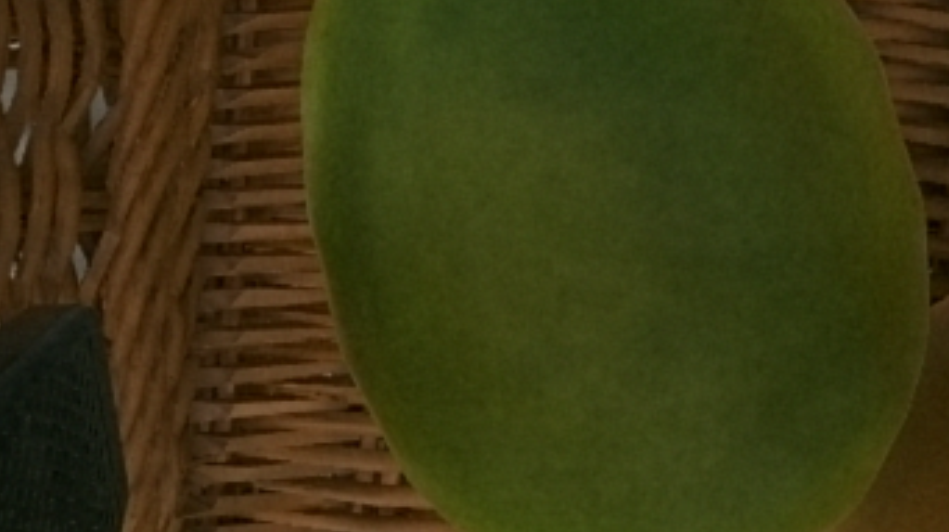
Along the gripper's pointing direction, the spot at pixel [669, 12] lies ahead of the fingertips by 8mm.
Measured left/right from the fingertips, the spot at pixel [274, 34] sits 37mm to the left.
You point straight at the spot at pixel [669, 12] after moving 8mm to the right and 31mm up.
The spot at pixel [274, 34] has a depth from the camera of 184mm.
